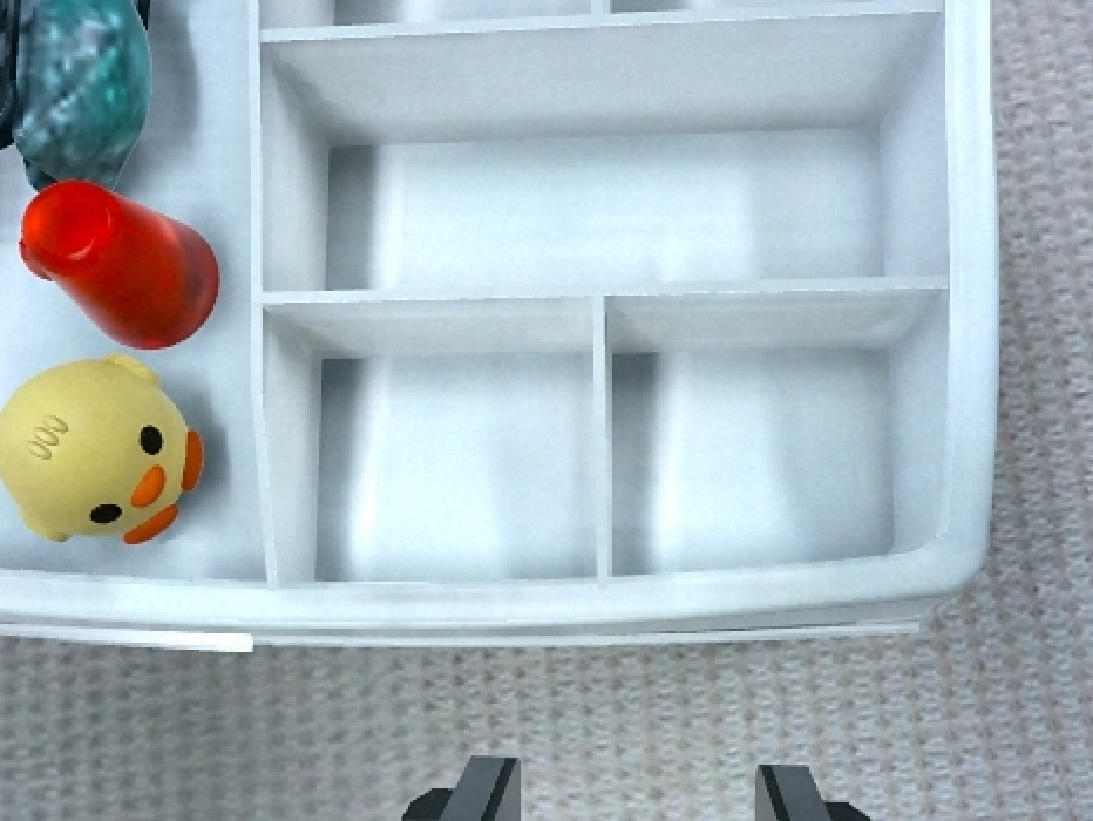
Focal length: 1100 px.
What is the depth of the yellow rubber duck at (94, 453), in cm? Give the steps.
Actual size ≈ 3.7 cm
Edges: (38, 373), (152, 536)
Size in pixels = √((152 − 38)² + (536 − 373)²) = 199 px
Distance = focal length × actual size ÷ size in pixels = 1100 × 3.7 ÷ 199 = 20.5 cm
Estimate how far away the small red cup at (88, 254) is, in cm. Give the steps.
Actual size ≈ 3.9 cm
Edges: (21, 225), (213, 310)
Size in pixels = √((213 − 21)² + (310 − 225)²) = 210 px
Distance = focal length × actual size ÷ size in pixels = 1100 × 3.9 ÷ 210 = 20.4 cm
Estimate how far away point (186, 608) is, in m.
0.196
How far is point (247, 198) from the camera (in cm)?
22.9
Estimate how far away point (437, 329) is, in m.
0.202
